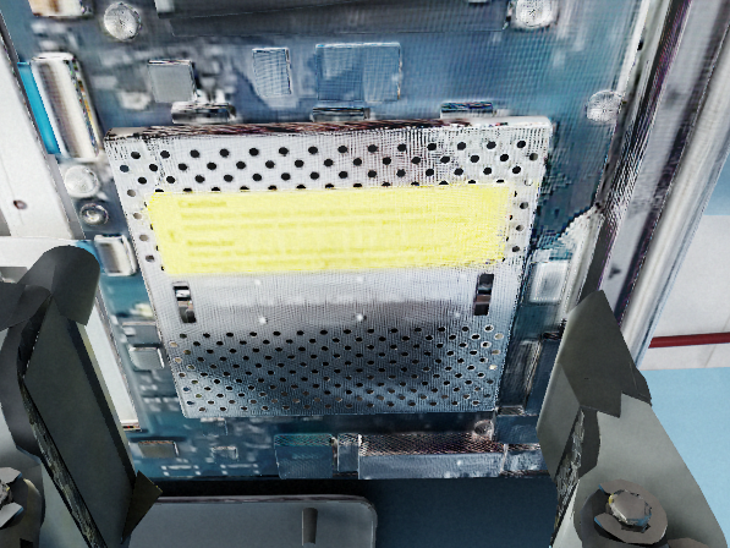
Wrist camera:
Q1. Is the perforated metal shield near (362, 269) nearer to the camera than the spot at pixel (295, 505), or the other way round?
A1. The perforated metal shield near (362, 269).

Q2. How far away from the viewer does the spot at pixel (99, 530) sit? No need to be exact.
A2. 11 cm.

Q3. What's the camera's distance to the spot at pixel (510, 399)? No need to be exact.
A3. 17 cm.

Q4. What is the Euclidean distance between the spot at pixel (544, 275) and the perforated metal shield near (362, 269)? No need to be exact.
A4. 4 cm.

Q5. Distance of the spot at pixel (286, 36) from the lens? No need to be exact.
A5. 10 cm.

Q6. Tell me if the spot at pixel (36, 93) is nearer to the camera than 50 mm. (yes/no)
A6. No.

